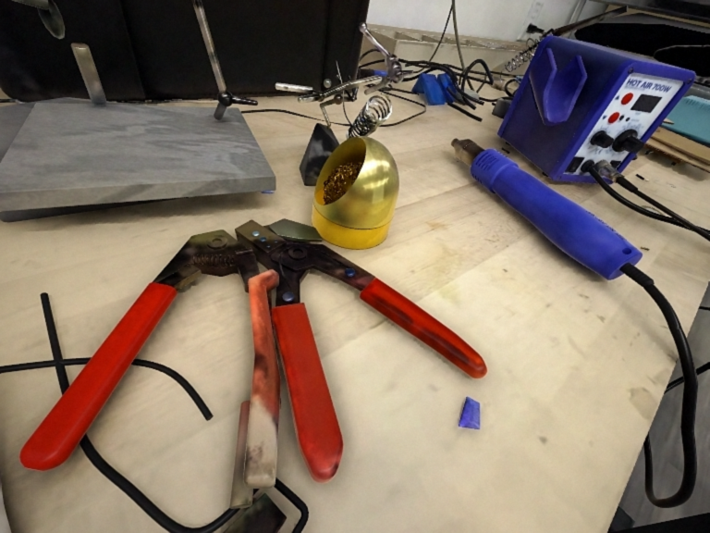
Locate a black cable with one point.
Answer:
(686, 411)

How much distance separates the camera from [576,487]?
144 millimetres

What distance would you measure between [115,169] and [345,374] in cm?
19.5

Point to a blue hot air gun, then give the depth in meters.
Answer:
(612, 263), 0.244 meters

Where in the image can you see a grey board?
(42, 175)

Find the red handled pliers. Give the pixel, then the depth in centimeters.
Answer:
(293, 338), 16.1 centimeters

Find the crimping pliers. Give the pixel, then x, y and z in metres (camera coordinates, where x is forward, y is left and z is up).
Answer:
(106, 375), at (0.132, 0.106, -0.046)

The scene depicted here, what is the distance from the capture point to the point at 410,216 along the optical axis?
0.290 meters

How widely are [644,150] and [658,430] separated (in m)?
1.233

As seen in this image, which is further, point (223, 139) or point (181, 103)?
point (181, 103)

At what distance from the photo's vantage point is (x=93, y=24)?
309 mm

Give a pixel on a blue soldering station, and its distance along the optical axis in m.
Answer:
(591,112), 0.347 m

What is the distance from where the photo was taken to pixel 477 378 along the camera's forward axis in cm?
17.0

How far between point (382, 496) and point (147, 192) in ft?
0.707

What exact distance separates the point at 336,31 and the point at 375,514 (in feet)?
1.831

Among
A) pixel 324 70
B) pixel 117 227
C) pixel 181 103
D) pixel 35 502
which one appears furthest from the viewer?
pixel 324 70

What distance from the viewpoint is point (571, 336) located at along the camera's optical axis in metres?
0.214

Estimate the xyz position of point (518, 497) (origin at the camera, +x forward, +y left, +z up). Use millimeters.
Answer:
(137, -73, -103)

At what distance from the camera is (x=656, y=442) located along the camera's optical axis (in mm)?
1178

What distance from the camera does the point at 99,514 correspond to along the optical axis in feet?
0.364

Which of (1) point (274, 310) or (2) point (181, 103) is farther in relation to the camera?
(2) point (181, 103)

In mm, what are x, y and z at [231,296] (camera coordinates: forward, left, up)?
(189, 76, -18)

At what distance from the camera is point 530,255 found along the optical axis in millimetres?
277
